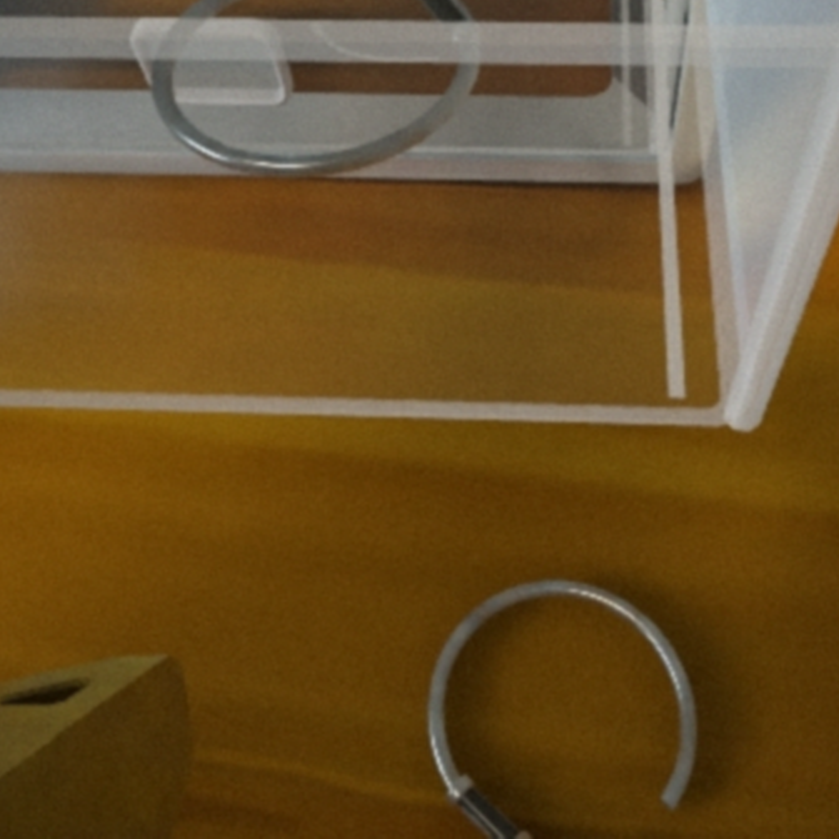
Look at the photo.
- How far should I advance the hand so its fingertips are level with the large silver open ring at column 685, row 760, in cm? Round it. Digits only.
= 5
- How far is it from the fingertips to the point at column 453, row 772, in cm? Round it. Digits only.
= 8
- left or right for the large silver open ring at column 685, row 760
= right
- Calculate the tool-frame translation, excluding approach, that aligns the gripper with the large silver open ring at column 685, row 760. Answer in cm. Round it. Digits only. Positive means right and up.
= [3, -6]
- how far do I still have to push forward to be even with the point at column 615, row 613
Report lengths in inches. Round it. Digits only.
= 3
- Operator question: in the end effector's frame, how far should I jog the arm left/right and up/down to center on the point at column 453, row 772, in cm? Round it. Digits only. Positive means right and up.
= [-1, -6]
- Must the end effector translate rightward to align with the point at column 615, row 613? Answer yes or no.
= Yes.
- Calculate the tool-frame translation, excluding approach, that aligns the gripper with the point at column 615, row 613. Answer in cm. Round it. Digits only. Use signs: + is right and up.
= [2, -4]
